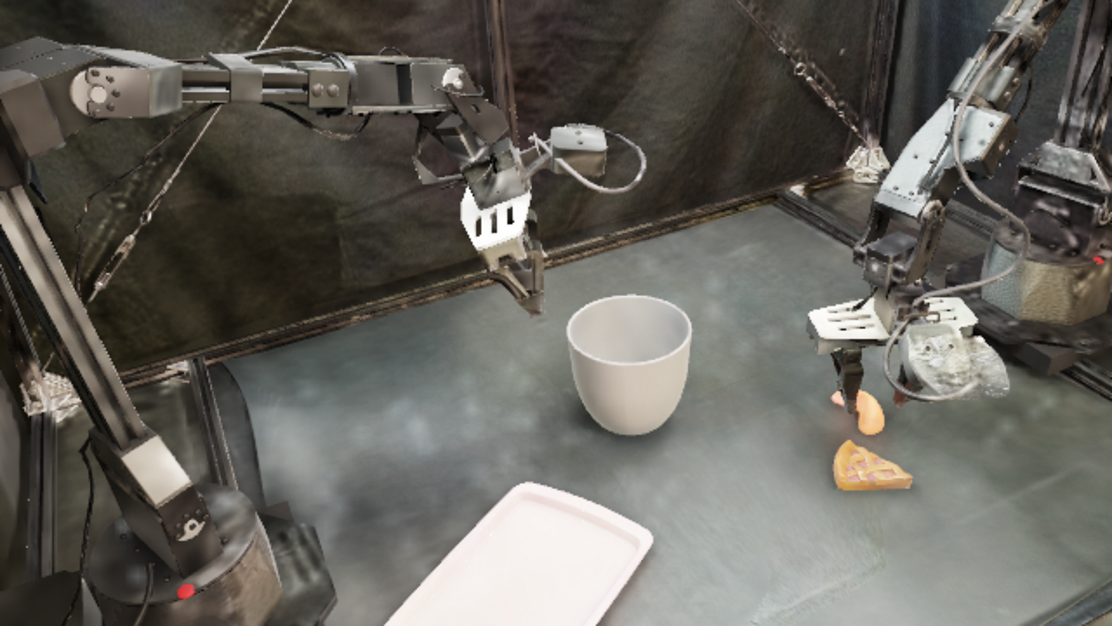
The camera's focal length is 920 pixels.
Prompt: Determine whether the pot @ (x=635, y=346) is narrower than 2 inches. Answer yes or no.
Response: No.

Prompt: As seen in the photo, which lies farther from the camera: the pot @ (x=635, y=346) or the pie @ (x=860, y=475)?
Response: pot

